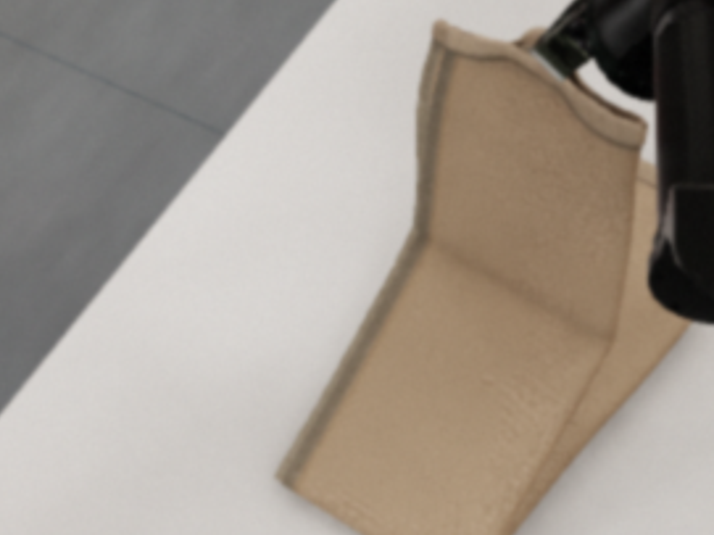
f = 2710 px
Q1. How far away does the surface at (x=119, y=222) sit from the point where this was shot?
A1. 3.10 m

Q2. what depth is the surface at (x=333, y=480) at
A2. 1.88 m

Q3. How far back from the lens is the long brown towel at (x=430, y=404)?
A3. 1.87 m

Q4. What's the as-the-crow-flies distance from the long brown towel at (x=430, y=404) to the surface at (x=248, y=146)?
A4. 0.33 m

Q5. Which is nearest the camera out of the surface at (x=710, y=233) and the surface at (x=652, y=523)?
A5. the surface at (x=710, y=233)

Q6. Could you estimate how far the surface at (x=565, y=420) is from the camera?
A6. 1.84 m

